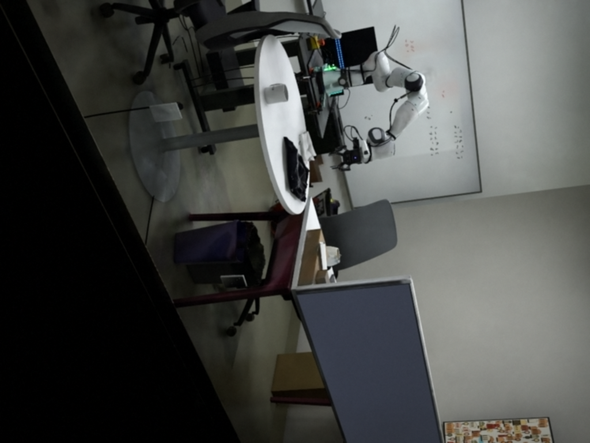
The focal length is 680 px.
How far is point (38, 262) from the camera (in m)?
2.547
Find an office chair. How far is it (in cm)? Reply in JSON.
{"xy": [224, 26], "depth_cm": 323.9}
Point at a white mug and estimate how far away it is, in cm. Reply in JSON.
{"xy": [273, 97], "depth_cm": 311.0}
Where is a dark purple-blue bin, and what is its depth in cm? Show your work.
Position in the image: (208, 246)
Opposite edges: (174, 243), (244, 241)
Span in pixels = √((244 - 174)² + (243 - 241)²) = 70 px
Physical span ≈ 38.8 cm
Depth = focal length × physical span / span in pixels = 680 × 38.8 / 70 = 376.9 cm
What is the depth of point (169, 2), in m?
4.102
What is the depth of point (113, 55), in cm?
332.2
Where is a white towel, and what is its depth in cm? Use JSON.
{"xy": [307, 154], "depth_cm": 378.8}
